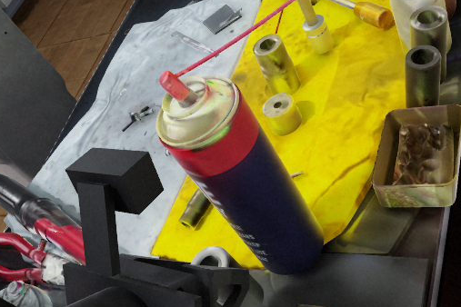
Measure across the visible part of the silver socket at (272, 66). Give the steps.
True size ≈ 3.2 cm
Opposite edges: (261, 72), (291, 59)
Size in the image = √((291 − 261)² + (72 − 59)²) = 33 px
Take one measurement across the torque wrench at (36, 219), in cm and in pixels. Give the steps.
True size ≈ 4.0 cm
Opposite edges: (29, 231), (50, 199)
Size in the image = √((50 − 29)² + (231 − 199)²) = 38 px
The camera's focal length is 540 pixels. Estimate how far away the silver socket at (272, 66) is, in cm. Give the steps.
Depth = focal length × true size / size in the image = 540 × 3.2 / 33 = 52.4 cm
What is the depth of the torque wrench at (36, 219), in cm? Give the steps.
Depth = focal length × true size / size in the image = 540 × 4.0 / 38 = 56.8 cm
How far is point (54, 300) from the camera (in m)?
0.548
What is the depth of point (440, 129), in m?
0.437
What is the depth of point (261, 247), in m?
0.397
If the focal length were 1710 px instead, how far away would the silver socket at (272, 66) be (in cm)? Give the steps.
Depth = focal length × true size / size in the image = 1710 × 3.2 / 33 = 165.8 cm
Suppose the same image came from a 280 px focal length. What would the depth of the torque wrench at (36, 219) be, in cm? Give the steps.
Depth = focal length × true size / size in the image = 280 × 4.0 / 38 = 29.5 cm
